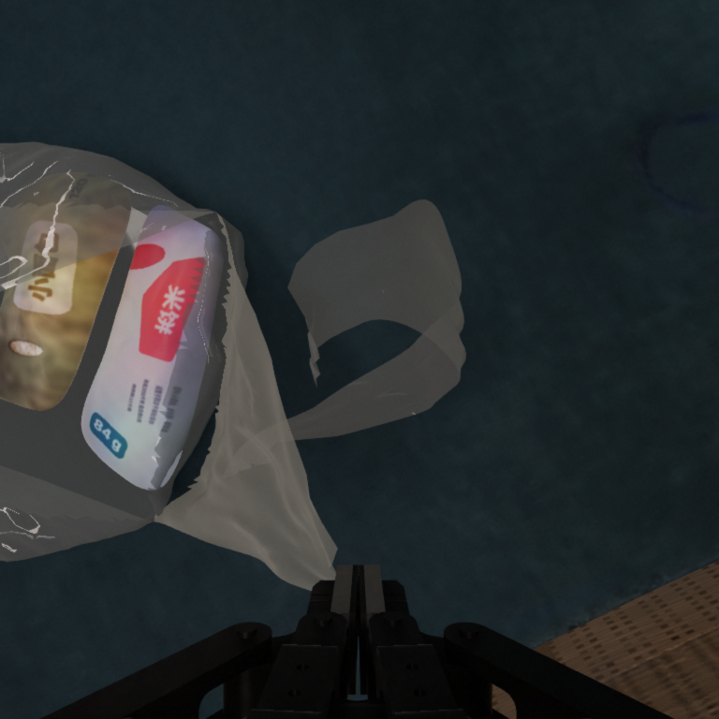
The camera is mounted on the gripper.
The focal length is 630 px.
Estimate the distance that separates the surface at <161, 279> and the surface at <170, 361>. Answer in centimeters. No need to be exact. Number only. 5
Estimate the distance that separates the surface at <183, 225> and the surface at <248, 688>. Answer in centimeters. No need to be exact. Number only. 33
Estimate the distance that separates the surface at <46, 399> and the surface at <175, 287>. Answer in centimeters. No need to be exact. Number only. 11
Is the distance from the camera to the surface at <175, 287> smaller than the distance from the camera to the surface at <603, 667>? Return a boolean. true
